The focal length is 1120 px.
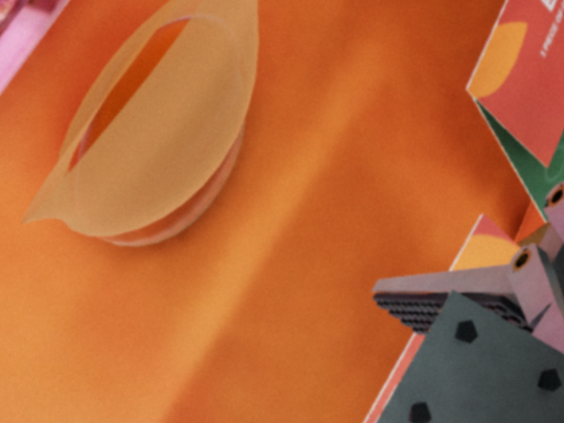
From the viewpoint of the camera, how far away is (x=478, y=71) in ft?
1.254

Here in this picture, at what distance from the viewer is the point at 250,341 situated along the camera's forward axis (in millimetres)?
485

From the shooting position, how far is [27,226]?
48.0 cm

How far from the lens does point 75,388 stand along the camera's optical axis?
18.48 inches

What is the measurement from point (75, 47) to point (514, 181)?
8.17 inches

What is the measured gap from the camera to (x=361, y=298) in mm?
496

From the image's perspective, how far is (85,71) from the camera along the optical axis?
49.7 centimetres

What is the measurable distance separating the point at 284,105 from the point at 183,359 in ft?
0.400

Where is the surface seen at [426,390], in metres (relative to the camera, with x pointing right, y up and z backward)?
(0.024, -0.030, -0.185)

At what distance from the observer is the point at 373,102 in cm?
51.6

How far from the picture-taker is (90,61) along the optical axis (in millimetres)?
498

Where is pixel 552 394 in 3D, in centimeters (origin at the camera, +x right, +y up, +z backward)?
(4.5, -3.1, -18.5)

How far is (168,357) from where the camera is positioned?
1.567ft

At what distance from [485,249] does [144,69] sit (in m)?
0.140

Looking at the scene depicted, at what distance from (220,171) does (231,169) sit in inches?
0.66

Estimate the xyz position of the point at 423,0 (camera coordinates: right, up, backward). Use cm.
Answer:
(6.7, 10.0, -53.0)
